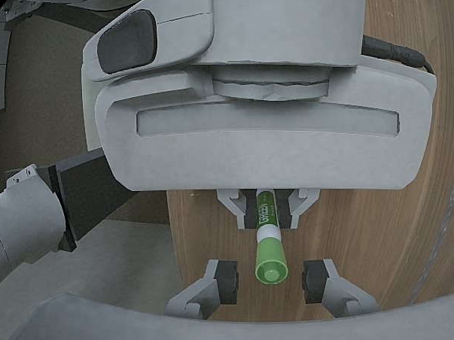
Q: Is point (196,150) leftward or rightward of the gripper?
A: Left
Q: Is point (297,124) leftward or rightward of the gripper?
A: Right
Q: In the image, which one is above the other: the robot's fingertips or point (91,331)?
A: The robot's fingertips
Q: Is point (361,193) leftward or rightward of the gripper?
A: Right
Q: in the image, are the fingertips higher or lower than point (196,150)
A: Lower
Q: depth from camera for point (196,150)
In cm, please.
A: ~11 centimeters
